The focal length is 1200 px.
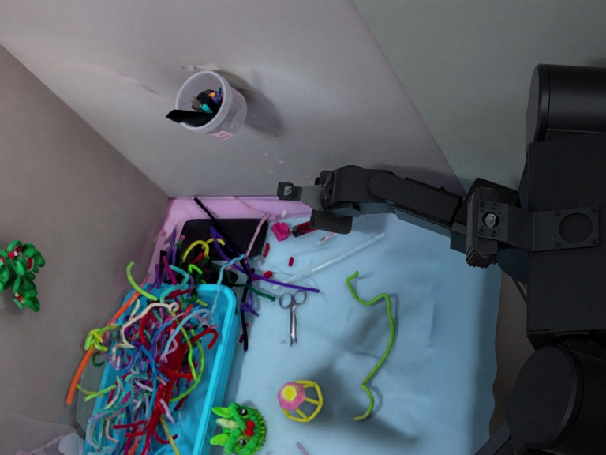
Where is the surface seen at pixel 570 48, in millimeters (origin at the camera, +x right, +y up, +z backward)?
(361, 242, -1627)

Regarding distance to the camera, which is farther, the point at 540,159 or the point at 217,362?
the point at 217,362

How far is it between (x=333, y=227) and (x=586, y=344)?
725 millimetres

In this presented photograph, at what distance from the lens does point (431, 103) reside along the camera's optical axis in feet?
5.963

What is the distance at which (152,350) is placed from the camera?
2047 mm

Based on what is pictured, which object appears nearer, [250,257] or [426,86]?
[426,86]

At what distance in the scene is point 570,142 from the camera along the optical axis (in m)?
1.485

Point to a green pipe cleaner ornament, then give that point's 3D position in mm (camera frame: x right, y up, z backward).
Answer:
(23, 269), at (-431, -65, -1832)

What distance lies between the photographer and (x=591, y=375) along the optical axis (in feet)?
4.380

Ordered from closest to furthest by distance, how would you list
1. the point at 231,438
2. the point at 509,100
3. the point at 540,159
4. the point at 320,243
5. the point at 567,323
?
the point at 567,323 → the point at 540,159 → the point at 509,100 → the point at 231,438 → the point at 320,243

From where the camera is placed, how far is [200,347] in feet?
6.897

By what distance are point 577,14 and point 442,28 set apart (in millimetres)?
183

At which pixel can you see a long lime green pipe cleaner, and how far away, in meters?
(366, 413), 1.961 meters

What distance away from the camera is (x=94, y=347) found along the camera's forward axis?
82.89 inches

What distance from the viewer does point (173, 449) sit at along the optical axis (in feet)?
6.638

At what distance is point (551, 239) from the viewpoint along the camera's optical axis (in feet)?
4.691

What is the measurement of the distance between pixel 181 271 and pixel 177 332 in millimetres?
118

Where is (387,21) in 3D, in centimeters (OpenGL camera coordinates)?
(11.6, 28.1, -163.8)

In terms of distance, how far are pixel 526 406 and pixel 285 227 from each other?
2.912 feet
